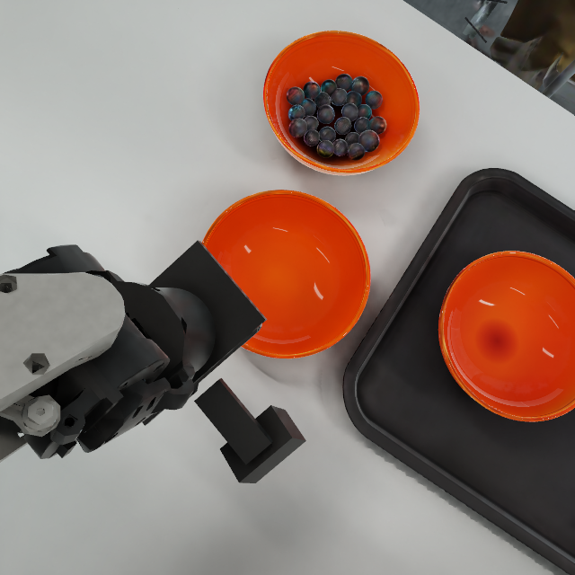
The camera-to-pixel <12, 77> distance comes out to 561 mm.
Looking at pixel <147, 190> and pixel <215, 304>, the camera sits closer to pixel <215, 304>.
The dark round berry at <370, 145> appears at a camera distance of 555 mm.
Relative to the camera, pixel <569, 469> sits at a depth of 528 mm.
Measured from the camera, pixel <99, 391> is 197 mm away.
